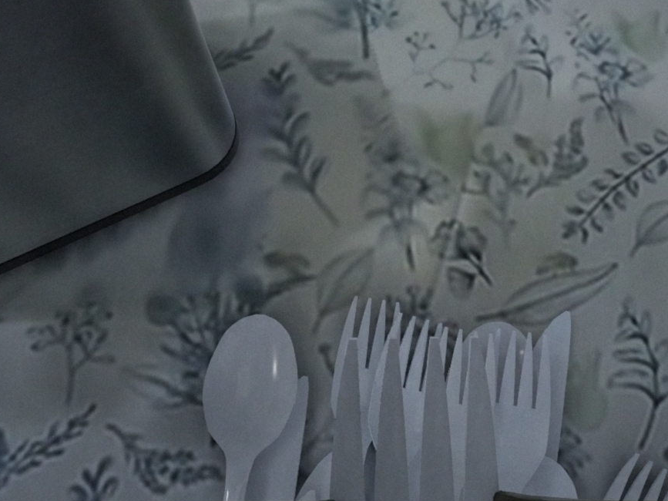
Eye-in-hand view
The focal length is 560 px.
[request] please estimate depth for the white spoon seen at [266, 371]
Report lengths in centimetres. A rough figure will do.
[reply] 20 centimetres
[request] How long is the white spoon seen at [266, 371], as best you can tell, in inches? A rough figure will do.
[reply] 2 inches
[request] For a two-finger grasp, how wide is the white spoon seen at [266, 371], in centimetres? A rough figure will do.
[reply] 3 centimetres
